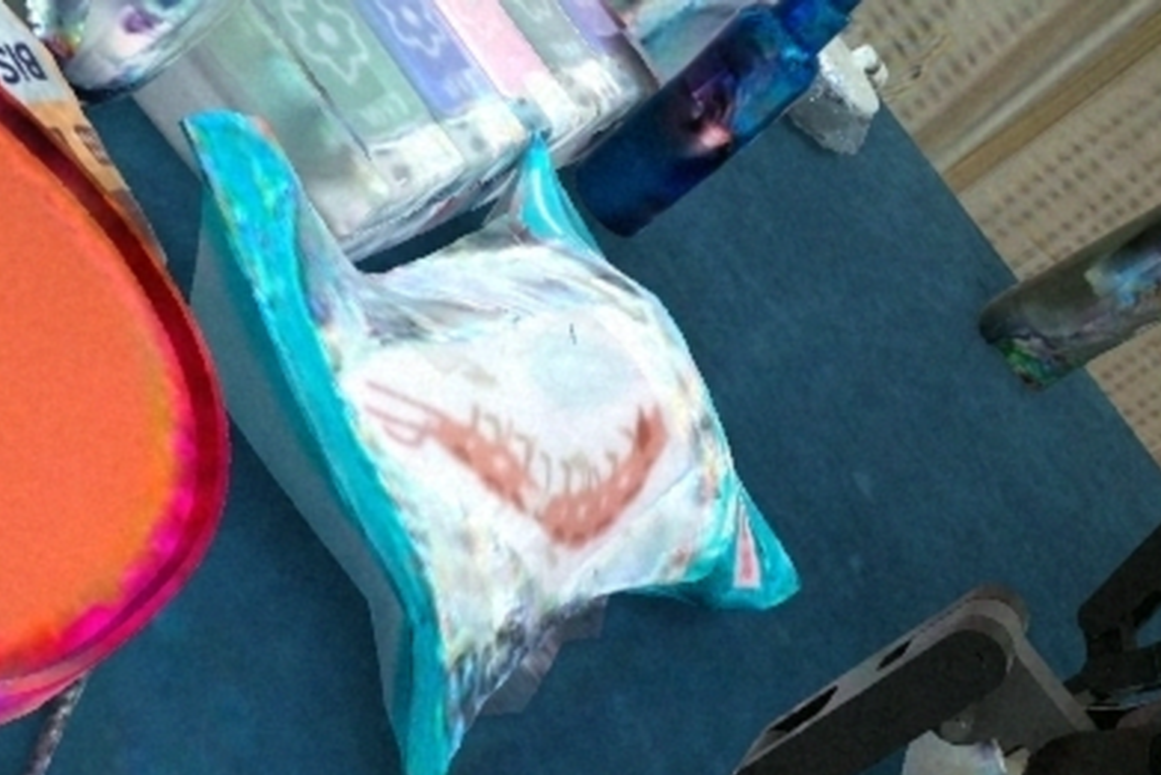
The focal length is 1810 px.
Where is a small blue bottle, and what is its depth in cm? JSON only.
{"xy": [773, 34], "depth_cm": 67.1}
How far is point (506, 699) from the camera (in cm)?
49.8
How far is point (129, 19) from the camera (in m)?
0.47
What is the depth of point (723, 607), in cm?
57.9
